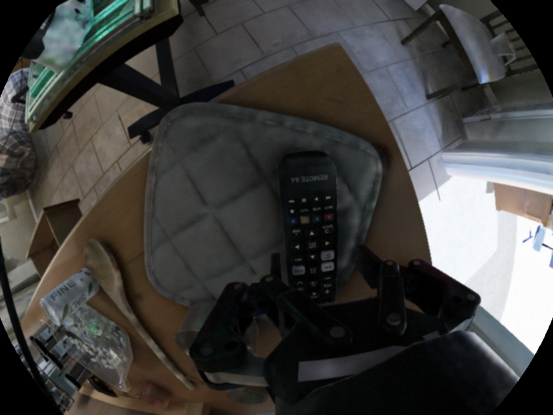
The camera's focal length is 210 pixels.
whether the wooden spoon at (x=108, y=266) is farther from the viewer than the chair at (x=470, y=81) Nope
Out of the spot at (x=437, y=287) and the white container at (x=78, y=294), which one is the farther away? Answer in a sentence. It would be the white container at (x=78, y=294).
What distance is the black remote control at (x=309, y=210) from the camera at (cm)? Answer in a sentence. The black remote control at (x=309, y=210) sits about 14.6 cm away.
